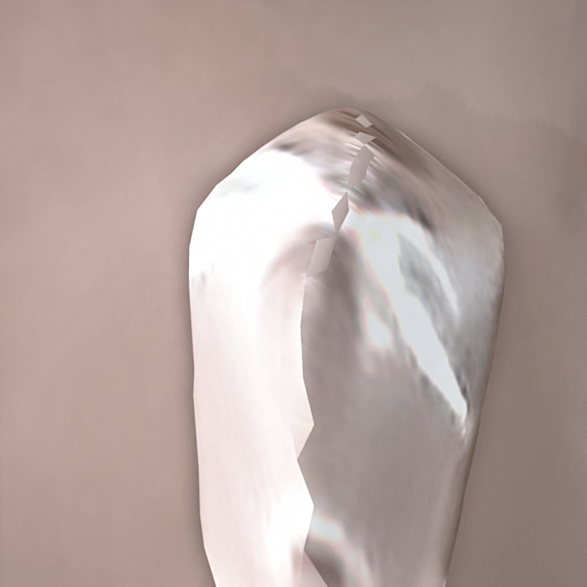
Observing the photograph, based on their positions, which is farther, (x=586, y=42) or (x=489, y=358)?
(x=586, y=42)

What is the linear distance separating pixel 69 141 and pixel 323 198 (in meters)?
0.062

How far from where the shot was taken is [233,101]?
0.557 ft

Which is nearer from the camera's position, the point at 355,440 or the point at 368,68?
the point at 355,440

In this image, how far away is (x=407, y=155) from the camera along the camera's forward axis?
0.174 meters

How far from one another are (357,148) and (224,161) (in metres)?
0.035

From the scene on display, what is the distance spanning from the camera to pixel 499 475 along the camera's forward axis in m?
0.209

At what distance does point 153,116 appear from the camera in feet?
0.529

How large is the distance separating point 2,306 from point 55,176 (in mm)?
32

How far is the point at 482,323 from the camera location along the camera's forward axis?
0.184 metres

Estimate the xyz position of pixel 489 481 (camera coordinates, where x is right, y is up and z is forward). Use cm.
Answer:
(6.2, -5.9, 20.8)

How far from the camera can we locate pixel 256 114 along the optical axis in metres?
0.172

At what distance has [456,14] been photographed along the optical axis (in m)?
0.198

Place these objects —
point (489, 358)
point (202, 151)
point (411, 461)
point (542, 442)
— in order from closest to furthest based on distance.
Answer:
point (411, 461)
point (202, 151)
point (489, 358)
point (542, 442)

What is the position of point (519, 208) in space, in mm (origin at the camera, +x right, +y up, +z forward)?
(72, 27, 210)

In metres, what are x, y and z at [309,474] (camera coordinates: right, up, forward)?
(0.003, -0.033, 0.121)

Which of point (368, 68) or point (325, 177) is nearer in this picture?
point (325, 177)

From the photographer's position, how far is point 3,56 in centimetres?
14.7

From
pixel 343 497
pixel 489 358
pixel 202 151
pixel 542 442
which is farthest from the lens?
pixel 542 442

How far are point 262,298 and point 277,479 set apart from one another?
0.035 m

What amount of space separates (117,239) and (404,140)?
0.270 ft

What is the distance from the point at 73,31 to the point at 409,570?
0.473ft

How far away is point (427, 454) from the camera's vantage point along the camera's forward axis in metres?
0.153
